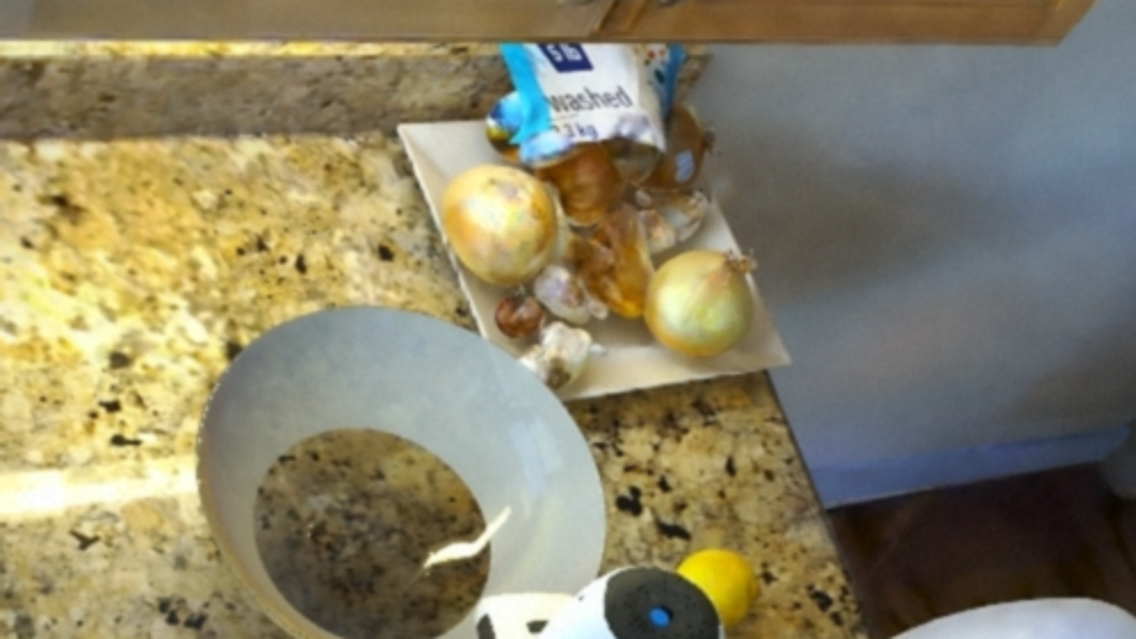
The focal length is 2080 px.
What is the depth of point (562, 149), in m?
1.668
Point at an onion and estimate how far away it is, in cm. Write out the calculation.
Pixel: (489, 217)
Edge pixels: (445, 192), (551, 252)
Size in the image = sqrt((551 - 445)^2 + (252 - 192)^2) = 122 px
Real size ≈ 9.5 cm
Depth = focal length * real size / size in the image = 2080 * 9.5 / 122 = 162.0 cm
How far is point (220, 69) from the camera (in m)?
1.578
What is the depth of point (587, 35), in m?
1.161
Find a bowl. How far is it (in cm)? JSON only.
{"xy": [354, 496], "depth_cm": 153.1}
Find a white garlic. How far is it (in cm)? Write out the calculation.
Pixel: (560, 368)
Edge pixels: (540, 333), (582, 371)
Size in the image = sqrt((582 - 540)^2 + (371 - 333)^2) = 57 px
Real size ≈ 4.4 cm
Depth = focal length * real size / size in the image = 2080 * 4.4 / 57 = 160.6 cm
